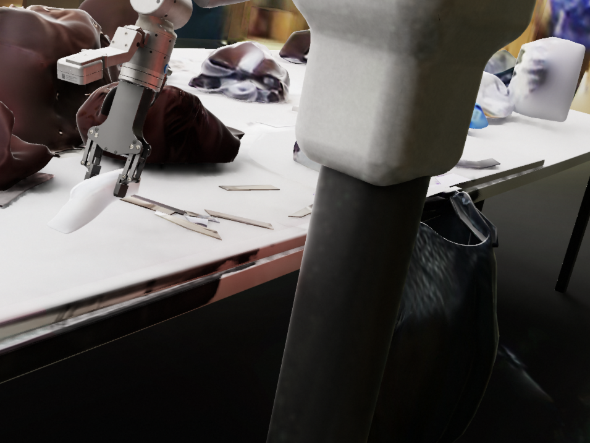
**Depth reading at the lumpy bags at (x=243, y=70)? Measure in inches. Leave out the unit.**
91.5

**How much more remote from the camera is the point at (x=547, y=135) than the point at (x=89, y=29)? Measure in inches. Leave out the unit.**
43.3

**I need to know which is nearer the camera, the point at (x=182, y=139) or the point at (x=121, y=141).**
point at (x=121, y=141)

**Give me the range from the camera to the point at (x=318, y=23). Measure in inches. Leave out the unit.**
31.7

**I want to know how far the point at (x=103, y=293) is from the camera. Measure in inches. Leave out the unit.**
34.3

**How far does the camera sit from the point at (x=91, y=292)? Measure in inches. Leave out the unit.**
34.1

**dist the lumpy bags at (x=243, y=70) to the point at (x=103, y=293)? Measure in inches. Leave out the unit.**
61.1

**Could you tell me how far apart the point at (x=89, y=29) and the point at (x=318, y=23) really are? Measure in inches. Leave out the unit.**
32.2

